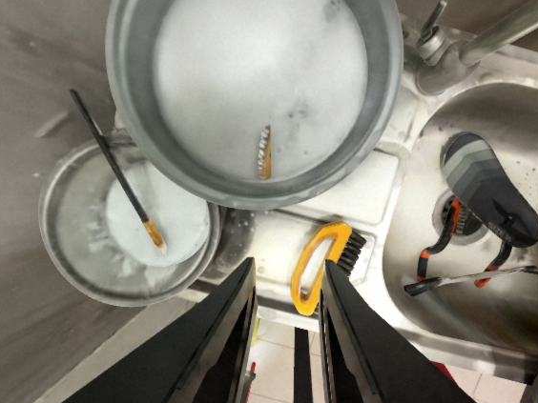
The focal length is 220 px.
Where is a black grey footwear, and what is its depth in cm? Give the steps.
Pixel: (470, 176)
Edge pixels: (452, 142), (525, 247)
Size in the image = sqrt((525 - 452)^2 + (247 - 142)^2) = 128 px
True size ≈ 21.2 cm
Depth = focal length * true size / size in the image = 220 * 21.2 / 128 = 36.4 cm
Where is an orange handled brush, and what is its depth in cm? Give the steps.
Pixel: (336, 231)
Edge pixels: (293, 303), (352, 229)
Size in the image = sqrt((352 - 293)^2 + (303 - 229)^2) = 95 px
True size ≈ 11.0 cm
Depth = focal length * true size / size in the image = 220 * 11.0 / 95 = 25.5 cm
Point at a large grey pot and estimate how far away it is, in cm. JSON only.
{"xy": [245, 63], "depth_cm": 19.6}
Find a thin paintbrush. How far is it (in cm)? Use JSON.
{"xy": [77, 98], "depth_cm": 17.6}
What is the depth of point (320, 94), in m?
0.20
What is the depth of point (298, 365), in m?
0.57
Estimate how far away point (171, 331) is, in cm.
5.2
